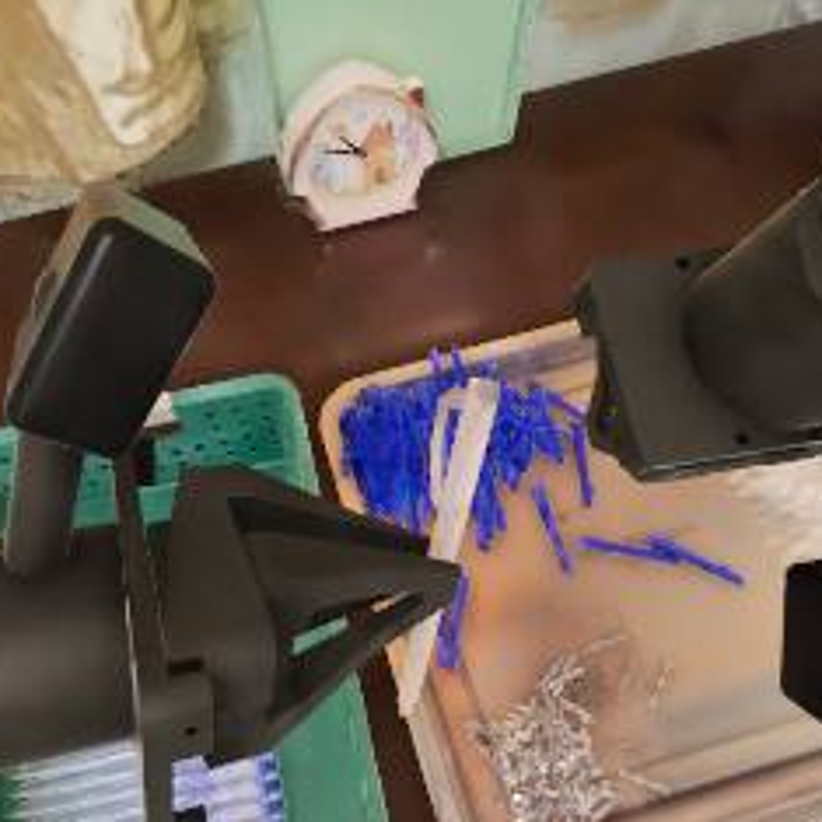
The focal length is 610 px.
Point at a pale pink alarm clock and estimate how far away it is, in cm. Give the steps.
Pixel: (365, 162)
Edge pixels: (279, 159), (430, 122)
Apparent size = √((430 − 279)² + (159 − 122)²) = 155 px
Real size ≈ 11.3 cm
Distance = focal length × real size ÷ apparent size = 610 × 11.3 ÷ 155 = 44.5 cm
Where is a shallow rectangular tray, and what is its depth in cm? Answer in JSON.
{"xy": [743, 722], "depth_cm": 31.4}
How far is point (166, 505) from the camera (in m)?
0.39
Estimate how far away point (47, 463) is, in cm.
12.5
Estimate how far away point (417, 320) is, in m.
0.45
